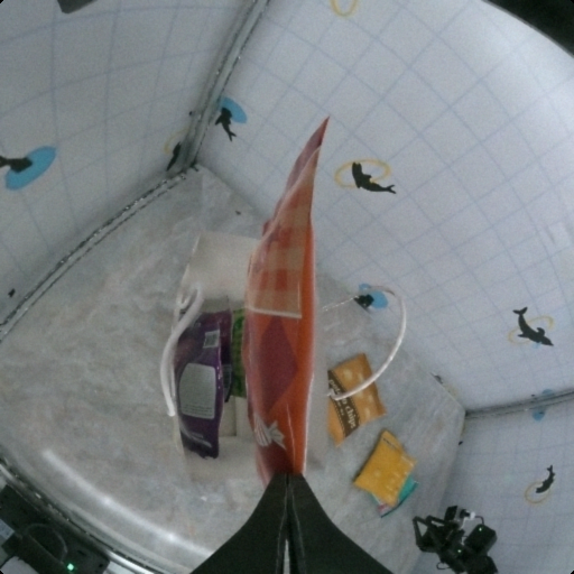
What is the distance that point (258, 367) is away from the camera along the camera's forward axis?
8.2cm

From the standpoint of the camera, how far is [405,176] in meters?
0.429

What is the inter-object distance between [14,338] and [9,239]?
159 mm

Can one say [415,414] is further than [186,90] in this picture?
Yes

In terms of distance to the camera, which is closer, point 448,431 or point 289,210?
point 289,210

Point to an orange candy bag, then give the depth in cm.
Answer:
(288,362), 7.3 cm

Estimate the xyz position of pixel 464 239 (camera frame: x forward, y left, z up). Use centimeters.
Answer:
(44.5, -33.5, 9.0)

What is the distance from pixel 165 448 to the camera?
14.12 inches

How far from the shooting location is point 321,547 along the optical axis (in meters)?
0.034

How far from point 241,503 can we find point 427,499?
1.832ft

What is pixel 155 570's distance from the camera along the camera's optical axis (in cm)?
26.1

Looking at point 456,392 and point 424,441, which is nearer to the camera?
point 424,441

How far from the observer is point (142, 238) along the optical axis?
0.468m

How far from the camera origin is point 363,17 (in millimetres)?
261

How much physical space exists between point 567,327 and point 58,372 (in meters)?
1.013

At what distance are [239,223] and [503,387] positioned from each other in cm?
89.3

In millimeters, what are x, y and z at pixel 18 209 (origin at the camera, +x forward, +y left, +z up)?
(247, 375, 109)

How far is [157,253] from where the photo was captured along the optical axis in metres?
0.473
